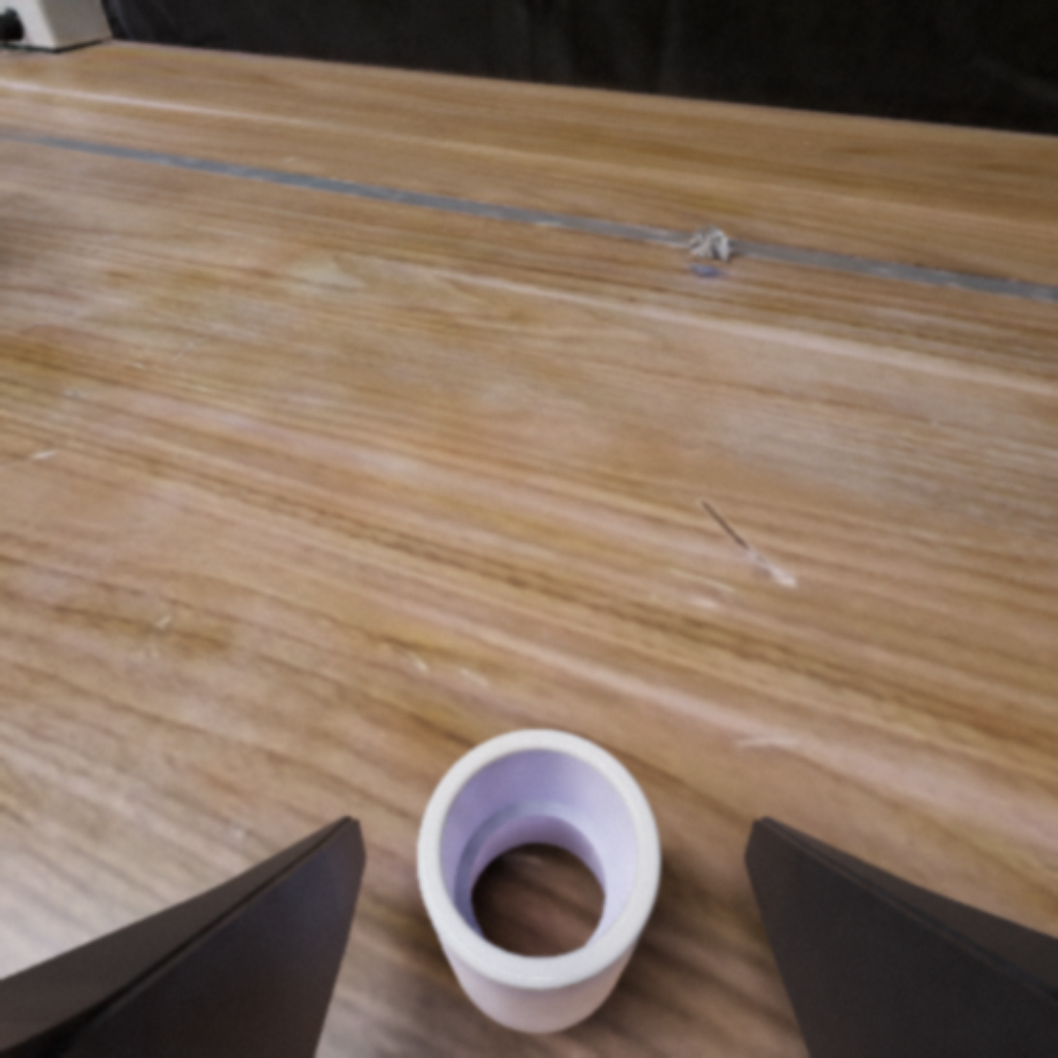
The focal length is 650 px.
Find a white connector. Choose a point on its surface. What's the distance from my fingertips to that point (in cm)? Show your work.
Where the fingertips would meet: at (555, 835), depth ≈ 11.3 cm
White connector: at (484, 819), depth ≈ 11.1 cm
Forward = object depth − fingertip depth = 11.1 − 11.3 = -0.2 cm
Right of the fingertips ≈ -1.2 cm
Down from the fingertips ≈ -0.4 cm
Distance = √(forward² + right² + down²) = √((-0.2)² + (-1.2)² + (-0.4)²) = 1.3 cm
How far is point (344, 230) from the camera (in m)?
0.34
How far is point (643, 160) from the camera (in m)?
0.41
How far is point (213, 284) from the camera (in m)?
0.30
